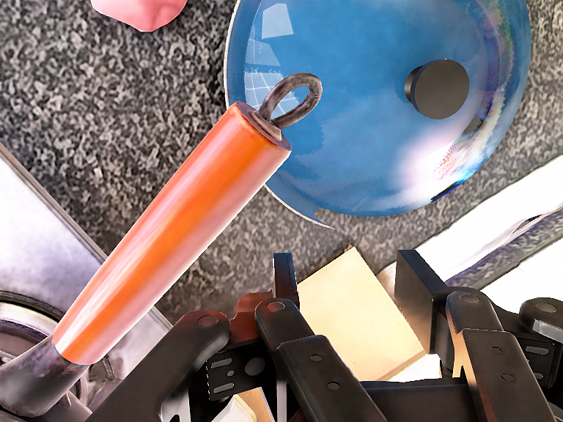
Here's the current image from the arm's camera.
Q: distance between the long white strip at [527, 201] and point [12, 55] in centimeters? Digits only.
52.5
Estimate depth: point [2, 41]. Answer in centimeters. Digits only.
39.0
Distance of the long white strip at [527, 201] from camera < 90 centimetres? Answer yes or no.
Yes
